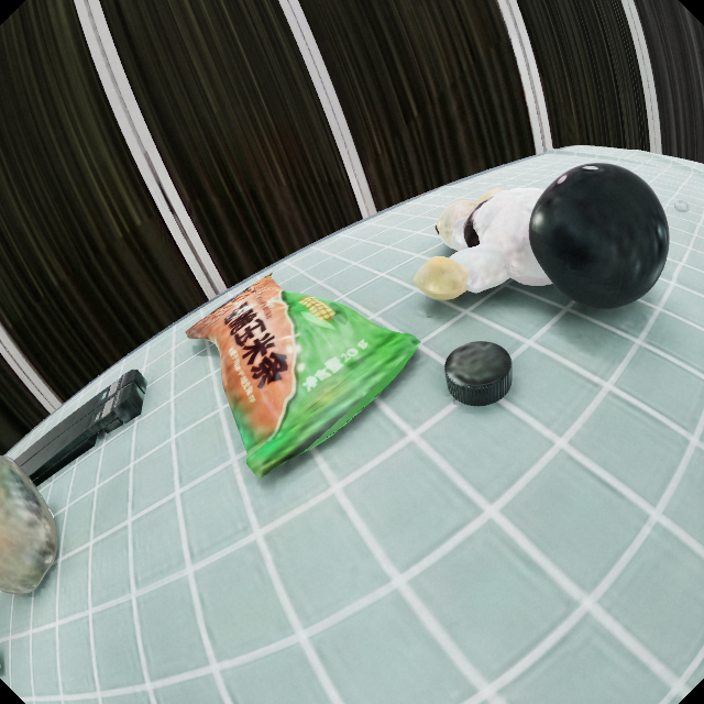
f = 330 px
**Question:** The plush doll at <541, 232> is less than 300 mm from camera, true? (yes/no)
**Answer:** yes

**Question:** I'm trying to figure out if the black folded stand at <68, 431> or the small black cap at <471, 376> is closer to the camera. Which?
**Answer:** the small black cap

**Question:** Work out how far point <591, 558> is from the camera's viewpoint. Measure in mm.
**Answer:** 69 mm

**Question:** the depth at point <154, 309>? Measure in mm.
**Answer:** 647 mm

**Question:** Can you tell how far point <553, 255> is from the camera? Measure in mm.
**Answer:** 130 mm

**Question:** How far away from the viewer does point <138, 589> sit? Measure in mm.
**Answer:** 103 mm

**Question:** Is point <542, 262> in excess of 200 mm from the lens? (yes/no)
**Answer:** no

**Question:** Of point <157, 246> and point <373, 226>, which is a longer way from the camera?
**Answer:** point <157, 246>

